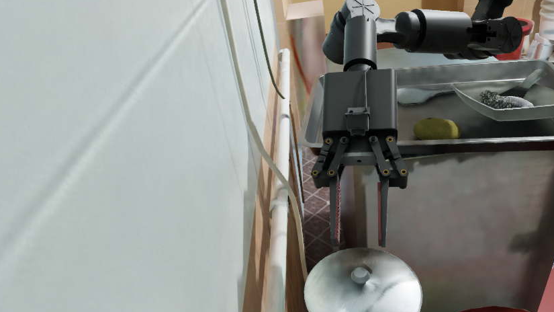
Does the kitchen utensil at column 534, row 76 fall at a range of less than 0.6 metres from the camera? Answer yes or no.
No.
Now find how far the steel mug at column 354, row 297 is from the kitchen utensil at column 534, row 76. [meters] Reply in plain English.
As the crow flies, the kitchen utensil at column 534, row 76 to the steel mug at column 354, row 297 is 0.801 metres.
Is the steel mug at column 354, row 297 in excess of 0.2 metres from the lens? Answer yes or no.
Yes.
How far off is the point at column 323, row 195 from whoever took this picture in meters? Reply in plain English.
The camera sees the point at column 323, row 195 at a depth of 1.972 metres.
Now find how far the point at column 488, row 104 is from the point at column 323, row 195. [meters] Reply in plain English.
The point at column 323, row 195 and the point at column 488, row 104 sit about 1.166 metres from each other.
Tell me how far into the scene the point at column 488, row 104 sits, measured from the camera. [meters] Reply in plain English.
In camera coordinates, the point at column 488, row 104 has a depth of 0.870 metres.
the depth at the point at column 391, row 153 in meters? Reply in plain English.
The distance from the camera to the point at column 391, row 153 is 0.475 metres.
how far away is the point at column 251, row 269 from the camera in this shot
[meters] Reply in plain English.
The distance between the lens and the point at column 251, row 269 is 0.539 metres.
